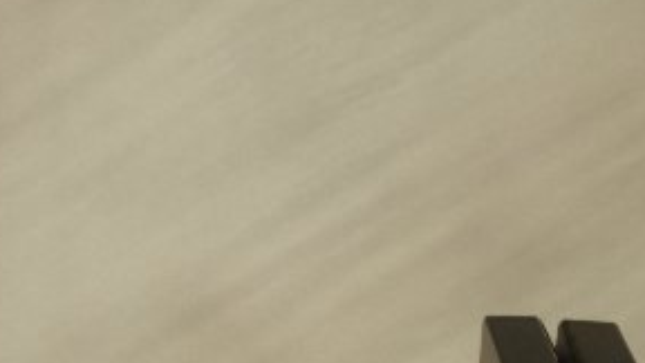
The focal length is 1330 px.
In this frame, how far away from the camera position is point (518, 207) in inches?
9.33

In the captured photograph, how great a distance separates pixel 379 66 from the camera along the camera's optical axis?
0.229 meters

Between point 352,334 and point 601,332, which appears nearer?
point 601,332

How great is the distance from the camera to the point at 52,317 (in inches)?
9.48

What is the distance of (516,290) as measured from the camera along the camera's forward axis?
0.792 feet

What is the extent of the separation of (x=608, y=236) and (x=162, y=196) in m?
0.080

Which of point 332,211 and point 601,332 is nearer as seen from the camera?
point 601,332

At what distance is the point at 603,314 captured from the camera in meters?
0.243

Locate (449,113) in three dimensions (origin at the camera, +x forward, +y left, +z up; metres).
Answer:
(0.232, -0.022, 0.012)

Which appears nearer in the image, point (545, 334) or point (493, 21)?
point (545, 334)

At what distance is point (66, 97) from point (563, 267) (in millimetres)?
94

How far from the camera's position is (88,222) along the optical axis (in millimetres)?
236

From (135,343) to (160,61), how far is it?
0.174ft

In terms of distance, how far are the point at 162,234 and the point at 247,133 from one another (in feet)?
0.079

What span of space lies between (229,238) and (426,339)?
0.041 metres

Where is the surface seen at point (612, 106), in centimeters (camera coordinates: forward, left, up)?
(23.2, -5.0, 1.3)

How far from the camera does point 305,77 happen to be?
0.753 feet

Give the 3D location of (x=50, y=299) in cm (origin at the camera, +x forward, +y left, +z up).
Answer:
(24.0, 5.0, -2.1)

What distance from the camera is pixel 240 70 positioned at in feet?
0.751

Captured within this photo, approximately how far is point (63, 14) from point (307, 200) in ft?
0.175

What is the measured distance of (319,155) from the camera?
0.766 ft
